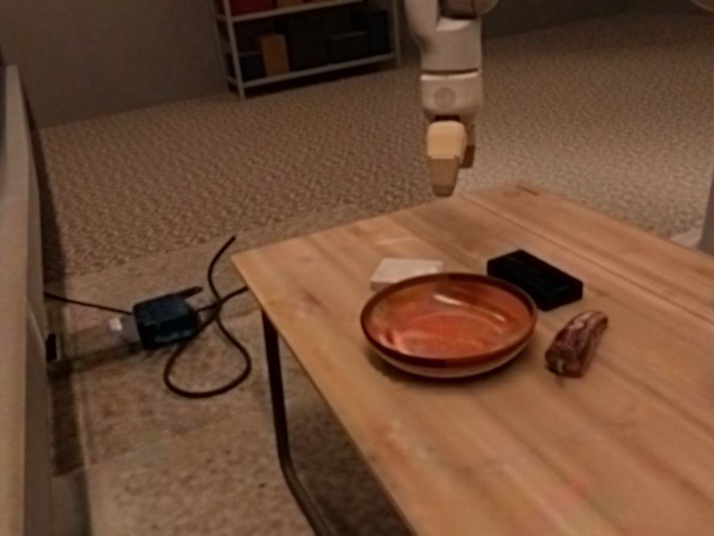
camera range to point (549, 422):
70.3 centimetres
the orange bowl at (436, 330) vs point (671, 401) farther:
the orange bowl at (436, 330)
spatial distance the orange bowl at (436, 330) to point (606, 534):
33.9 centimetres
